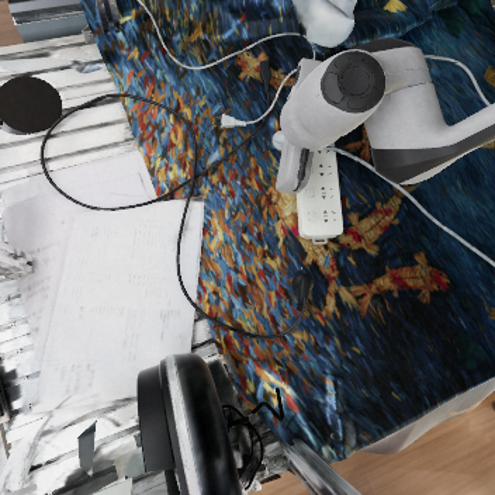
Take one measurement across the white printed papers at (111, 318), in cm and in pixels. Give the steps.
Physical span ≈ 28.8 cm
Edge pixels: (94, 209), (124, 397)
Apparent span = sqrt((124 - 94)^2 + (397 - 209)^2) = 190 px
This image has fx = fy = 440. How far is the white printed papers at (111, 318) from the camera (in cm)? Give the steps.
Depth = focal length * physical span / apparent span = 440 * 28.8 / 190 = 66.7 cm
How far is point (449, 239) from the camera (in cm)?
82.0
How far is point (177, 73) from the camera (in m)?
0.798
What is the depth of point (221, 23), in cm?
81.0
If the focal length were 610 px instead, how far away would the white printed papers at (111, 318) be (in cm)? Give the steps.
Depth = focal length * physical span / apparent span = 610 * 28.8 / 190 = 92.5 cm
